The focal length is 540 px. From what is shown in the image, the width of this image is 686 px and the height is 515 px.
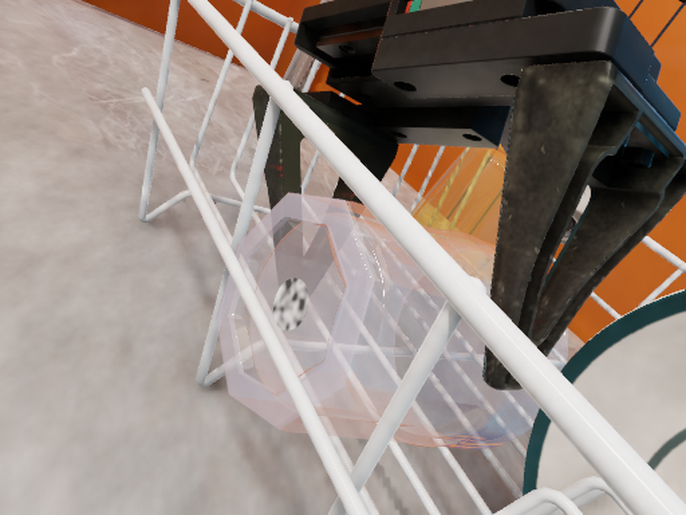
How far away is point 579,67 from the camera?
0.351 ft

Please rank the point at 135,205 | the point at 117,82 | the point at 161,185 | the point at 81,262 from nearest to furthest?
the point at 81,262
the point at 135,205
the point at 161,185
the point at 117,82

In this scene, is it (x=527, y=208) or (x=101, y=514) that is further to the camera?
(x=101, y=514)

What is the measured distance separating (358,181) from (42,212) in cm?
19.1

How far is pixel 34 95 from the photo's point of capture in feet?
1.08

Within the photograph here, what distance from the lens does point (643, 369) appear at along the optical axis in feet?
0.47

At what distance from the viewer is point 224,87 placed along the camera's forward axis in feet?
1.91

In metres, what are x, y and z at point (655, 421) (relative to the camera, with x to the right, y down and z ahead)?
(0.086, 0.045, 0.149)

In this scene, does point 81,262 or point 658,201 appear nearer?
point 658,201

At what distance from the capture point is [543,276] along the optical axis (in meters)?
0.13

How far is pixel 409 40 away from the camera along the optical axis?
5.59 inches

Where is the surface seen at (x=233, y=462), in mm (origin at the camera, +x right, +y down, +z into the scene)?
(-37, 70, 185)

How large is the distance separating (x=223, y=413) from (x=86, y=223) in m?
0.12

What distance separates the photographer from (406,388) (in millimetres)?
100

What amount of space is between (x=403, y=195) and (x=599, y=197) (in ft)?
1.53

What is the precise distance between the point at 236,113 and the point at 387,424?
47.0 cm

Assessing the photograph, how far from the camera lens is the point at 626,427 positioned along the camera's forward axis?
15.5 cm
